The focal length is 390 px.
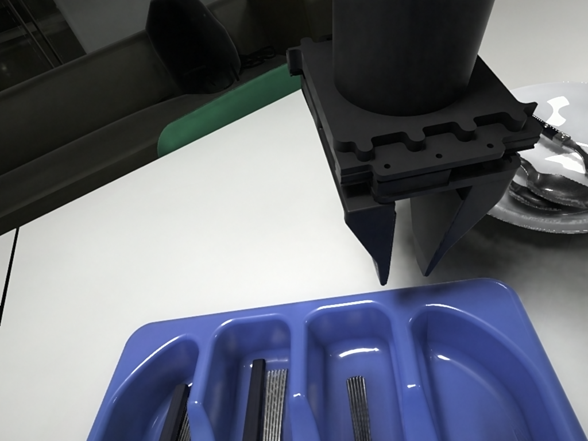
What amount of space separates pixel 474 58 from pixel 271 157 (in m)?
0.410

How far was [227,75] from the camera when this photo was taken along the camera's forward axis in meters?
1.755

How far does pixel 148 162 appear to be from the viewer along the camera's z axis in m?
1.605

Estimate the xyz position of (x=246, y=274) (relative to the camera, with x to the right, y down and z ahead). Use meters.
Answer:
(-0.047, 0.054, 0.384)

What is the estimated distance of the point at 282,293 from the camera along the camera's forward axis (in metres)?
0.353

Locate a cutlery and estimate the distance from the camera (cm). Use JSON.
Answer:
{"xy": [563, 195], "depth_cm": 33.8}

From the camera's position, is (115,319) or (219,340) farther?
(115,319)

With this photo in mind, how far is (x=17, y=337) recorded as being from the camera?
0.410m

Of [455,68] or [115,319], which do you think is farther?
[115,319]

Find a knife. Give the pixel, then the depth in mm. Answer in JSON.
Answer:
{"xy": [253, 433], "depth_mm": 258}

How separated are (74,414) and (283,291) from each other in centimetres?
20.0

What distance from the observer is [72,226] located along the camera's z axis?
21.72 inches

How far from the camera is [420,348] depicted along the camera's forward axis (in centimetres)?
24.8

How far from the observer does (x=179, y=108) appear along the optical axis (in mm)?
1723

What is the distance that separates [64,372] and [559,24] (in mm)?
800

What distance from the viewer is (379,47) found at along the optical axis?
0.131m

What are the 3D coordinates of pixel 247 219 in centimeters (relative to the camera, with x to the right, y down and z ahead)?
(-5.4, -0.2, 45.0)

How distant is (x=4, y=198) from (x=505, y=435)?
5.999ft

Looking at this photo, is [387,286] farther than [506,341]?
Yes
